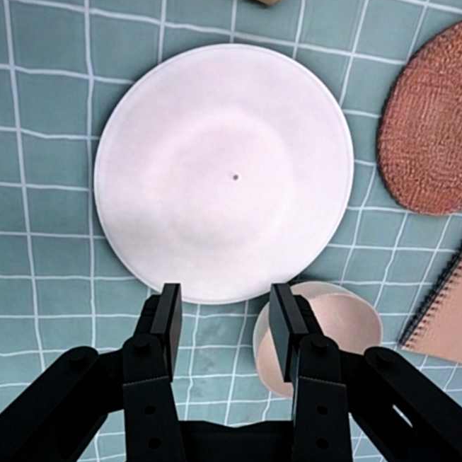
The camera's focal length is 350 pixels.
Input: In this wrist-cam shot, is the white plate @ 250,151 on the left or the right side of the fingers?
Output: Right
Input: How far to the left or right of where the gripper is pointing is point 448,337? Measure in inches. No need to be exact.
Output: Right: 10 inches
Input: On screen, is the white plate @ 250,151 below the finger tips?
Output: No
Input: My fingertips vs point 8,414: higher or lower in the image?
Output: Higher
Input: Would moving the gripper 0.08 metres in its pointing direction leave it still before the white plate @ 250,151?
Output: Yes
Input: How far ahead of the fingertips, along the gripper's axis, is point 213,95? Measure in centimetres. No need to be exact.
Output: 15 centimetres
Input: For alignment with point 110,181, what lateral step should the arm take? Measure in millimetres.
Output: Left: 81 millimetres
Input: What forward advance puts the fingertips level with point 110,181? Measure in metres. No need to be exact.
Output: 0.13 metres
